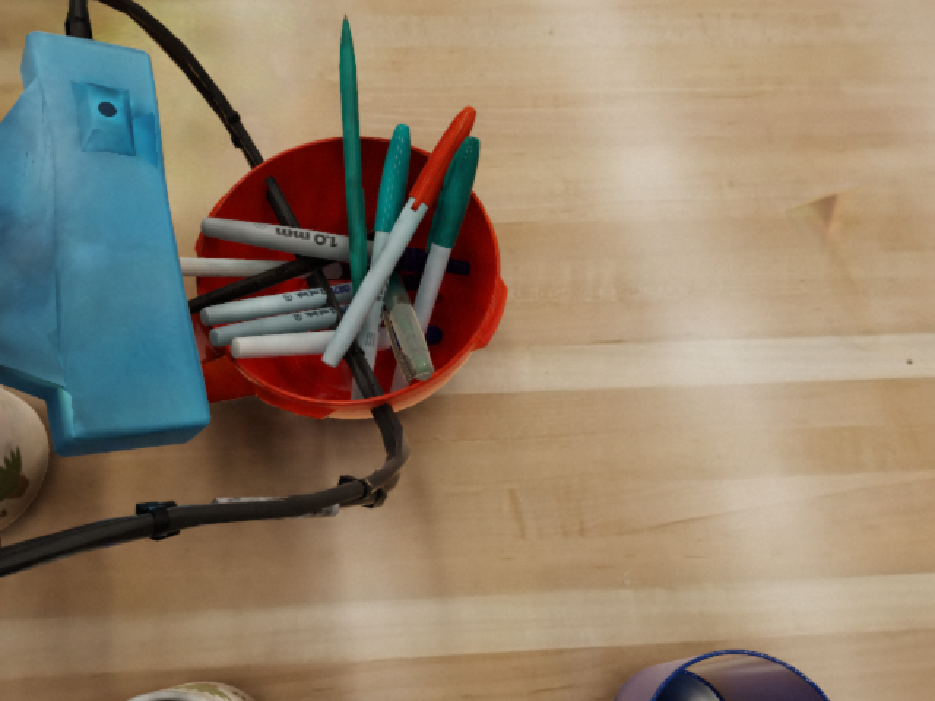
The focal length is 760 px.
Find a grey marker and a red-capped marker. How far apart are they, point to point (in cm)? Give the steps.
Grey marker: at (235, 231), depth ~ 34.7 cm
Red-capped marker: at (367, 289), depth ~ 35.1 cm
Offset across the image ~ 6.5 cm
Depth offset = 35.1 - 34.7 = 0.4 cm
Total distance = sqrt(offset across the image**2 + depth offset**2) = sqrt(6.5**2 + 0.4**2) = 6.5 cm
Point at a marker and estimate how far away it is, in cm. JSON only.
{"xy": [263, 307], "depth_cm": 34.7}
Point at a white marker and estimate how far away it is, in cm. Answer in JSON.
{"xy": [282, 341], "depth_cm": 34.0}
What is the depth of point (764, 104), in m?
0.489
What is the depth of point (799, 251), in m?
0.453
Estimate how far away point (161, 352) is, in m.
0.219
